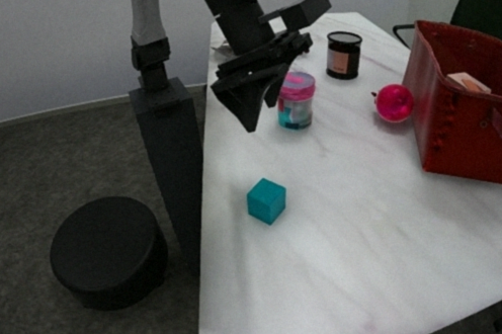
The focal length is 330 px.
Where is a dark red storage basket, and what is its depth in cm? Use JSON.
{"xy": [473, 135], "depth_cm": 41.3}
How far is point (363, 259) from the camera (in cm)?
39.3
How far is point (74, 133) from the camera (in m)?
2.053
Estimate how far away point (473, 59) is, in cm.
61.5
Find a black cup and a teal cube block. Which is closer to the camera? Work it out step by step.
Black cup: pixel (350, 45), depth ≈ 69.8 cm
Teal cube block: pixel (258, 197), depth ≈ 43.5 cm
Comparison: 43.5 < 69.8
Closer to the camera: teal cube block
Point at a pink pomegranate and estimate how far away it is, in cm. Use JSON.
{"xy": [394, 102], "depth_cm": 56.4}
